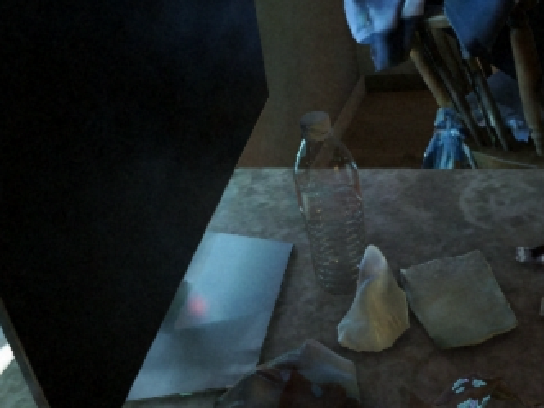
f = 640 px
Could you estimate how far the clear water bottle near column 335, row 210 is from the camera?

623 mm

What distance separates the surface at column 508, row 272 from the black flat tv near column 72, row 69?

479 mm

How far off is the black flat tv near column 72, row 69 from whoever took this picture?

408 mm

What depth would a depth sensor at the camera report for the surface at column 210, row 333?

675 mm

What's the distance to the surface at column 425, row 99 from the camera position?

2219 mm

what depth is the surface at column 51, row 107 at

384 mm

